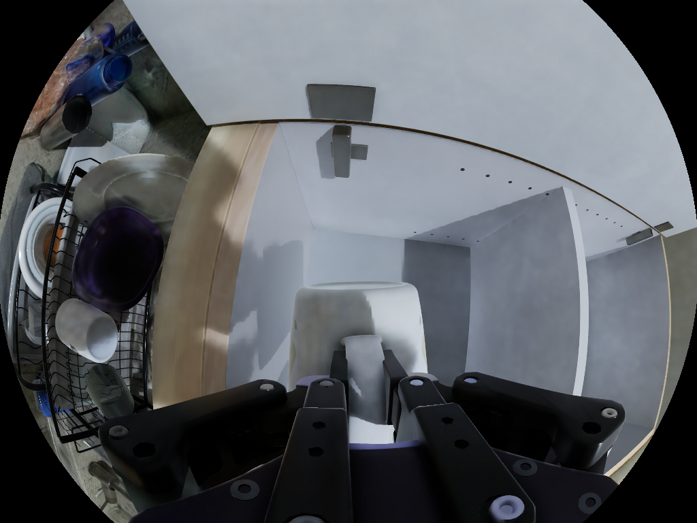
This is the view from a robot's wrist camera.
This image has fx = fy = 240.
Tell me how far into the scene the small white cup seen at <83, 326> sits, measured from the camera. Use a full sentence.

The scene depth at the small white cup seen at <83, 326> is 173mm.

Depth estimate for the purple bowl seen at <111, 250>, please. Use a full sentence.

From the lens, the purple bowl seen at <111, 250> is about 243mm away.

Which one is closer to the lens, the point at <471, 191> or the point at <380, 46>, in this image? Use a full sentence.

The point at <471, 191> and the point at <380, 46> differ in depth, and the closer of them is the point at <380, 46>.

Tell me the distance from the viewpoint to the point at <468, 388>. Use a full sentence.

The point at <468, 388> appears at a camera distance of 61mm.

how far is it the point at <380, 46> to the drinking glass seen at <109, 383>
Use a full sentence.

The point at <380, 46> and the drinking glass seen at <109, 383> are 508mm apart.

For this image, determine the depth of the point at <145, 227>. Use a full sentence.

Along the camera's viewing axis, the point at <145, 227> is 307mm out.

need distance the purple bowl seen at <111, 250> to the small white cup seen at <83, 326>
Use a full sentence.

The vector from the purple bowl seen at <111, 250> to the small white cup seen at <83, 326> has a length of 126mm.

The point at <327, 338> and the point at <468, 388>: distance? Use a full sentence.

As the crow flies, the point at <327, 338> to the point at <468, 388> is 79mm.

